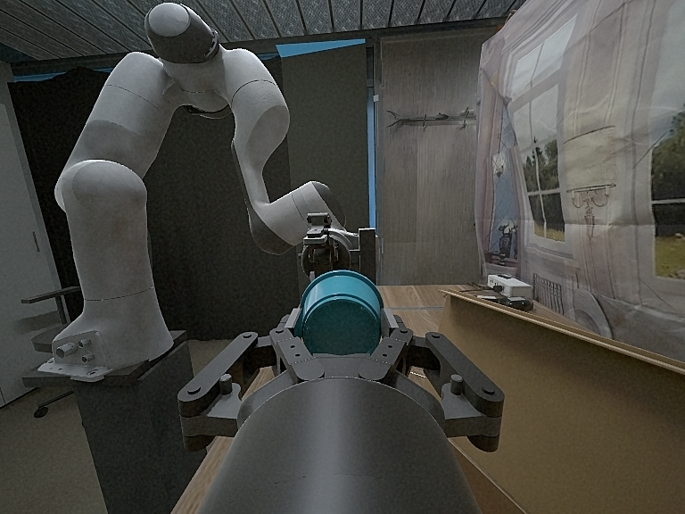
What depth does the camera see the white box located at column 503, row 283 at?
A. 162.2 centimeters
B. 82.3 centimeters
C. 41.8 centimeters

B

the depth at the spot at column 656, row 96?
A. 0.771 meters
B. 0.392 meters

B

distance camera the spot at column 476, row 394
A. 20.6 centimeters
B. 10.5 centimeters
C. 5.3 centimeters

B

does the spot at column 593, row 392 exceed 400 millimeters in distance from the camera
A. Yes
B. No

B

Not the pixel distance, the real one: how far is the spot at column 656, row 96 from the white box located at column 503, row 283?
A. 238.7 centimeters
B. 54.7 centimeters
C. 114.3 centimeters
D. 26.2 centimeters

B

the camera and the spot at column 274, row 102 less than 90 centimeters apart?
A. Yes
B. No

A

